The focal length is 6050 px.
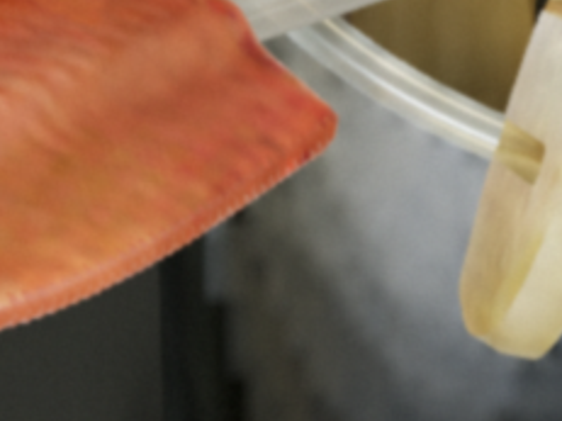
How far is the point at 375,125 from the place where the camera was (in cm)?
61.8

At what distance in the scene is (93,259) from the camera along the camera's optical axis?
0.54m

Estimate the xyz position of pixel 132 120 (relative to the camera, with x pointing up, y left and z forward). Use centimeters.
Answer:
(0.8, 1.4, 56.0)

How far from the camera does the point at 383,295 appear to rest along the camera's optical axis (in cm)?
64.5

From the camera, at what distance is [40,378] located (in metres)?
0.77

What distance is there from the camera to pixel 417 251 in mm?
632

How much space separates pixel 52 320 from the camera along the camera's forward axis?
772 mm

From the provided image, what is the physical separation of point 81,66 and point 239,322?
0.12 m

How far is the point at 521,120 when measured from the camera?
525 mm

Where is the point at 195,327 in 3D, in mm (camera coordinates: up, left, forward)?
(-14, 10, 703)

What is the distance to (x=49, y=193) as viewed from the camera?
54.6 centimetres

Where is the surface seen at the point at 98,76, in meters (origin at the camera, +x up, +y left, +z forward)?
(0.012, 0.017, 0.561)

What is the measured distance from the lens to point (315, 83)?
62.2 centimetres
